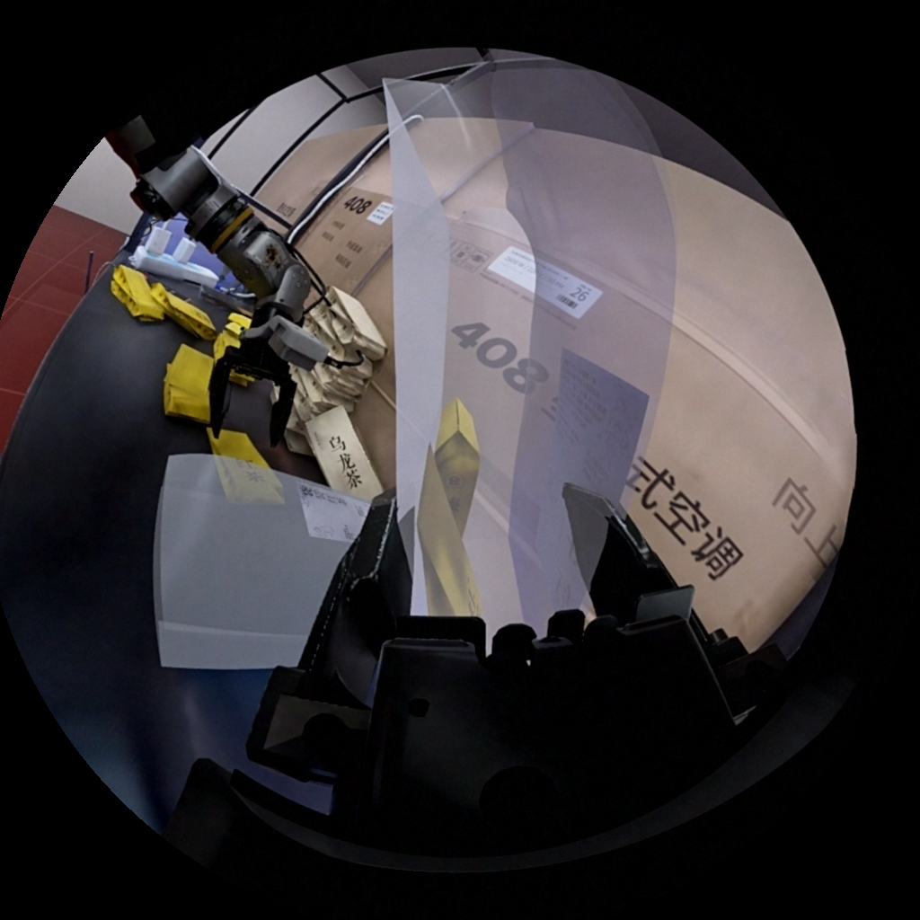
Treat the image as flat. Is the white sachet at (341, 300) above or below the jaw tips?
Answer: above
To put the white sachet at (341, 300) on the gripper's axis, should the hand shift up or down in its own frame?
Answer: up
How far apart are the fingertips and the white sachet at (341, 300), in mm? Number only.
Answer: 399
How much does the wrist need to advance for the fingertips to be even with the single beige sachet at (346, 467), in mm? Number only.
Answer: 240
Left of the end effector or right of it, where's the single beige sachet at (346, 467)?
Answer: left
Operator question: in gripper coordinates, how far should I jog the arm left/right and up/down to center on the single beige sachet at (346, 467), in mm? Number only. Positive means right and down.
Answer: (-147, 123)
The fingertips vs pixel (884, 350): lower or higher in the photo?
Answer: lower
